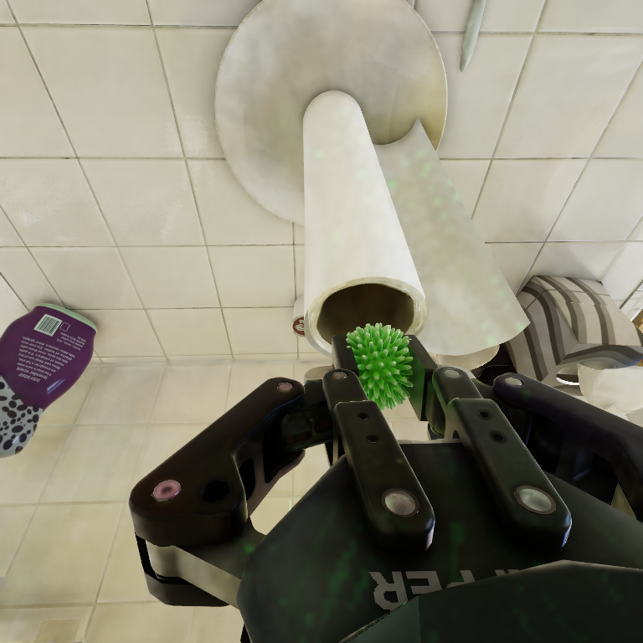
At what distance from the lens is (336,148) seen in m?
0.262

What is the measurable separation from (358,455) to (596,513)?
48 millimetres

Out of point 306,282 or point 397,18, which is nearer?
point 306,282

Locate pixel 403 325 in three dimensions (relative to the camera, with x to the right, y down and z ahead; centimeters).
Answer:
(4.3, 0.2, 19.6)

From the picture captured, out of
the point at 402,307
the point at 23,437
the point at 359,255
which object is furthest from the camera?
the point at 23,437

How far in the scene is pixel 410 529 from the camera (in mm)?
63

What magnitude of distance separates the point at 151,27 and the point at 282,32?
0.113 m

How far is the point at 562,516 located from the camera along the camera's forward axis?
66 mm

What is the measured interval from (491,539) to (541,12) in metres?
0.429

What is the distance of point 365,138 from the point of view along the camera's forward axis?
0.287m

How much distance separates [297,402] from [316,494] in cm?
3.6

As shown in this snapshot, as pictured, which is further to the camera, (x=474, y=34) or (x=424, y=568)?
(x=474, y=34)

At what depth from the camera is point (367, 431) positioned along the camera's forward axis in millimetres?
88

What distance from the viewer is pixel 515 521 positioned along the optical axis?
0.221ft

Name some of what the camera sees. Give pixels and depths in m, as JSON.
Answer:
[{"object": "green spiky ball", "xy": [381, 382], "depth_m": 0.147}, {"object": "white paper roll", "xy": [386, 197], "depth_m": 0.228}, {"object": "white utensil", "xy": [472, 24], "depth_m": 0.326}]

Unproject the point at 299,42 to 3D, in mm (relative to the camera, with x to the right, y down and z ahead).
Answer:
(-19, -241, 326)

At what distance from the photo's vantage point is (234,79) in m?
0.332

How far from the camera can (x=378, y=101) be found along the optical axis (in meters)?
0.364
